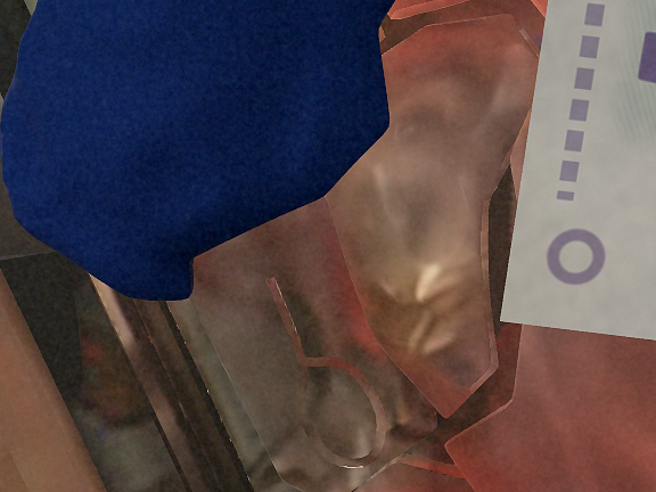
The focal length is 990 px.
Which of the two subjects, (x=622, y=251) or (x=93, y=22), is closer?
(x=93, y=22)

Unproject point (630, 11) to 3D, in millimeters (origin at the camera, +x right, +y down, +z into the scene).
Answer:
(57, -44, 186)

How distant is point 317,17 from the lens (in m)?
0.173

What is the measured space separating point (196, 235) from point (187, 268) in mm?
13

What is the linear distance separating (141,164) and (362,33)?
46 millimetres

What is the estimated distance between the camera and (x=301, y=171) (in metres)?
0.182

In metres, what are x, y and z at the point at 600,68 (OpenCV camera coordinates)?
(0.052, -0.034, 0.188)

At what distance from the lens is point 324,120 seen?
179 millimetres

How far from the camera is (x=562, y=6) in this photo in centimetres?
18.7

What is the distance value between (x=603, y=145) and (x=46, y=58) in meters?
0.106

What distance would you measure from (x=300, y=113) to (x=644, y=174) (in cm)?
6.9

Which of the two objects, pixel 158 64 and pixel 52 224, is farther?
pixel 52 224

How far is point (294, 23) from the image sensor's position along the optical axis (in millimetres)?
172

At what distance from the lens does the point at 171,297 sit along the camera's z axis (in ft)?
0.656

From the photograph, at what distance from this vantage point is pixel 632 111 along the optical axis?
0.190 metres

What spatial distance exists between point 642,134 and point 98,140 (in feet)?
0.336

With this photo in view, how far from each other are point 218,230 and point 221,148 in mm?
17

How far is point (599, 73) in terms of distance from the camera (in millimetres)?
189

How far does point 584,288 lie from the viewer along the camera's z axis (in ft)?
0.650

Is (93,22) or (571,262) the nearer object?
(93,22)

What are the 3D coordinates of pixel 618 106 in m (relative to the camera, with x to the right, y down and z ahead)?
(0.056, -0.027, 0.190)
